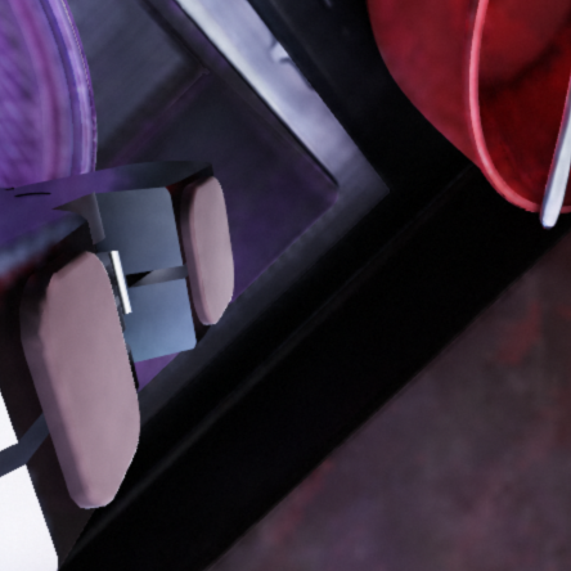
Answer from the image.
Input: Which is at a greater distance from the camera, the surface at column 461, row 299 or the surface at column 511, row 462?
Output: The surface at column 461, row 299
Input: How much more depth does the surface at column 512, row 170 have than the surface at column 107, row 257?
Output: 172 mm
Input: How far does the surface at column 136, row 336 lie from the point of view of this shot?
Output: 121 mm
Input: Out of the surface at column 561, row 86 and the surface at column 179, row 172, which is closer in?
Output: The surface at column 179, row 172
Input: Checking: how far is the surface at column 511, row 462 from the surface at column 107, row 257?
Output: 239 mm
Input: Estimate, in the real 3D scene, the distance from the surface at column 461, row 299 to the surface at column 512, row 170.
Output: 80 mm
